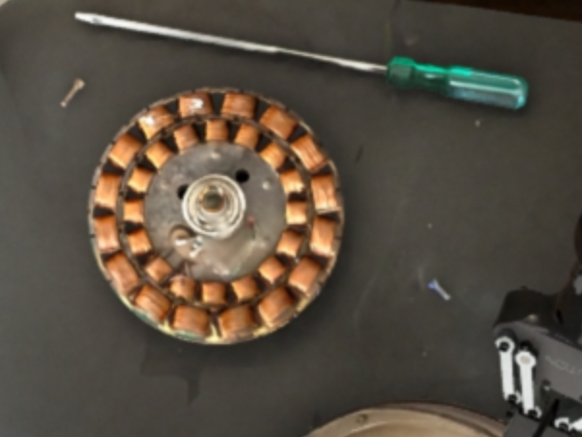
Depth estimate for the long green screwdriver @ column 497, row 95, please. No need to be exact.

Somewhere near 120 cm.

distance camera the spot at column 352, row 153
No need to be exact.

122 cm or so.

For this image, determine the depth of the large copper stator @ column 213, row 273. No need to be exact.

Roughly 116 cm.

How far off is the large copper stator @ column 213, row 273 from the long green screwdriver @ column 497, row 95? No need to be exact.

I get 20 cm.

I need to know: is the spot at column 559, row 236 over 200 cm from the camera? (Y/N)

N

